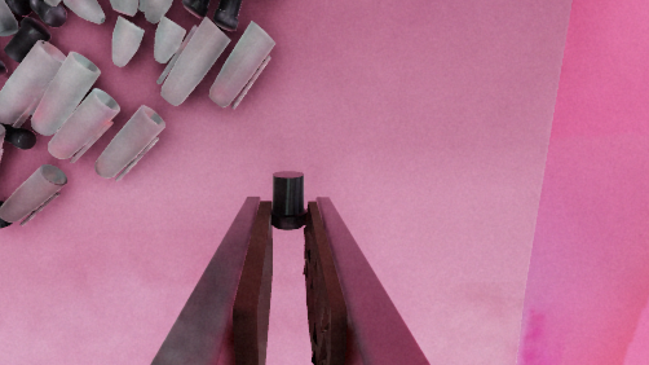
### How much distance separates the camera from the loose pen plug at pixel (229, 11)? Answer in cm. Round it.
11 cm

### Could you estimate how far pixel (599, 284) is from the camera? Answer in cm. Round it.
16 cm

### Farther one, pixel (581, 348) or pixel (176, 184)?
pixel (581, 348)

